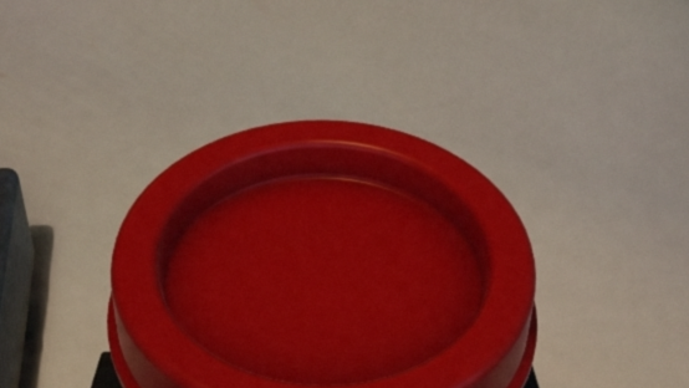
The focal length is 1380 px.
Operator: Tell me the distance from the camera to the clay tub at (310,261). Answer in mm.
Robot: 141mm
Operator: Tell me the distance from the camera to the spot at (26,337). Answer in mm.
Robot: 296mm
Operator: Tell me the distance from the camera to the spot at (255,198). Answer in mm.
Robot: 147mm
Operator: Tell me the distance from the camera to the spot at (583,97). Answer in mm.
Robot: 360mm
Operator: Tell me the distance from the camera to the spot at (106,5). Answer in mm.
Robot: 386mm
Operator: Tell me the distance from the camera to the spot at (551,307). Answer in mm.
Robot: 305mm
